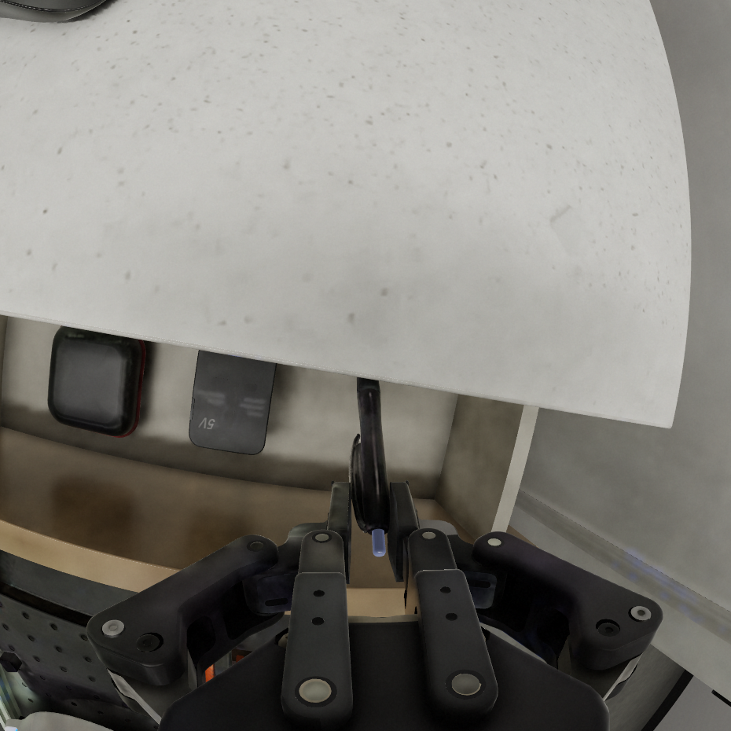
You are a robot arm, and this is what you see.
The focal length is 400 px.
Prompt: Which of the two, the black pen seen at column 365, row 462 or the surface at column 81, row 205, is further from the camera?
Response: black pen seen at column 365, row 462

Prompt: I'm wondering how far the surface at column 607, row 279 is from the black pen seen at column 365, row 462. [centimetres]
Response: 12.6

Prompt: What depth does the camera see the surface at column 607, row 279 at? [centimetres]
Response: 13.8

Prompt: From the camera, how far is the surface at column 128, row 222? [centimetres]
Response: 9.7

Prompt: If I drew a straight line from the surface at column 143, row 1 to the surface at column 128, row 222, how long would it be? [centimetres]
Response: 9.7

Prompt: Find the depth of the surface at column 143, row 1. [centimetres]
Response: 8.6

